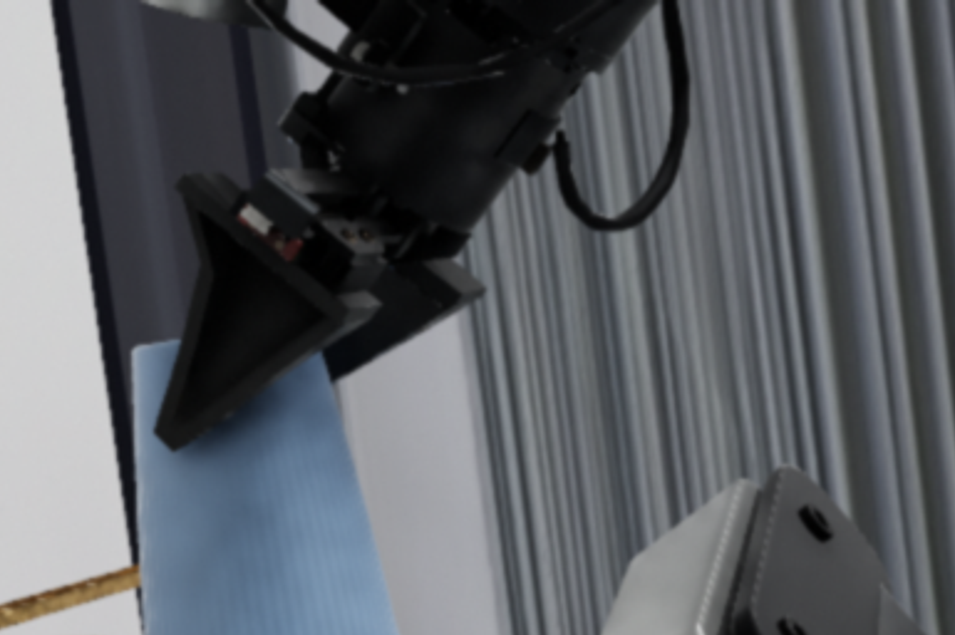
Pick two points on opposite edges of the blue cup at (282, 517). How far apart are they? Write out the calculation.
Actual span ≈ 7.1 cm
Edges: (139, 524), (369, 514)
Apparent span = √((369 - 139)² + (524 - 514)²) = 230 px
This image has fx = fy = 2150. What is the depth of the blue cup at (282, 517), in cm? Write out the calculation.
Depth = focal length · actual span / apparent span = 2150 · 7.1 / 230 = 66.4 cm
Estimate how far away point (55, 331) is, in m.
1.994
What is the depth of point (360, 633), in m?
0.647
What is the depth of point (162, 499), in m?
0.648
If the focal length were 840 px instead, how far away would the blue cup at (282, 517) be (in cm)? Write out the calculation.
Depth = focal length · actual span / apparent span = 840 · 7.1 / 230 = 25.9 cm
